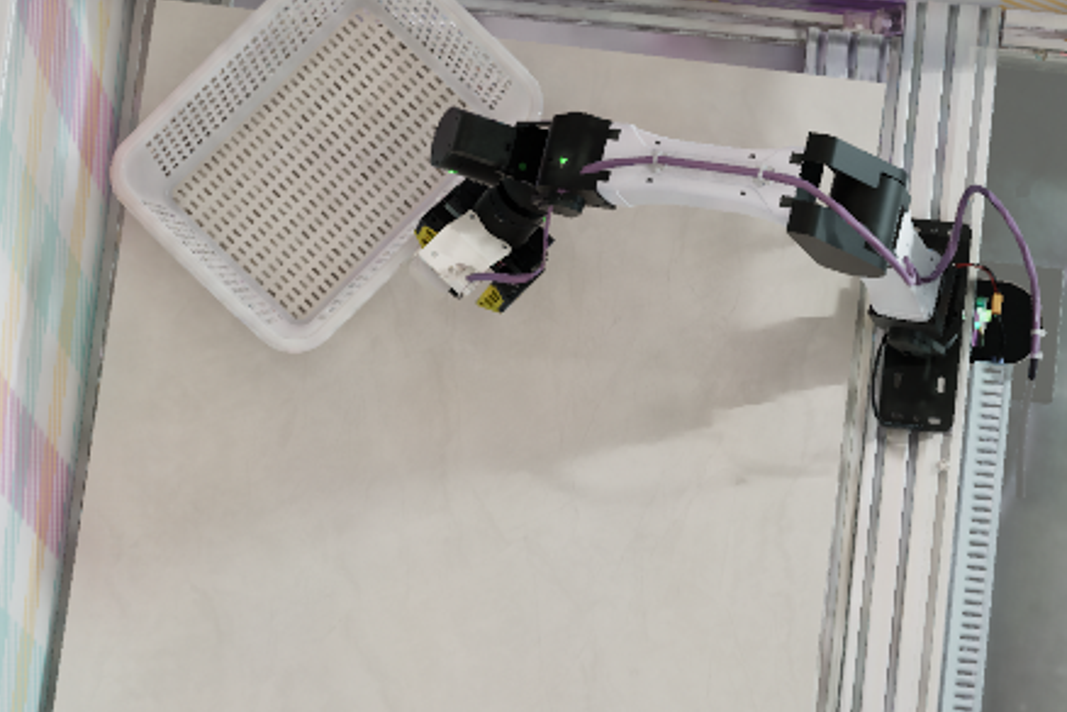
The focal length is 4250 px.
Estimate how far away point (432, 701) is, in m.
3.96
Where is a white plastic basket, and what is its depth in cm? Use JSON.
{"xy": [264, 310], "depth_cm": 398.1}
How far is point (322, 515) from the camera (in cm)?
400.1
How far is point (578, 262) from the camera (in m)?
4.03
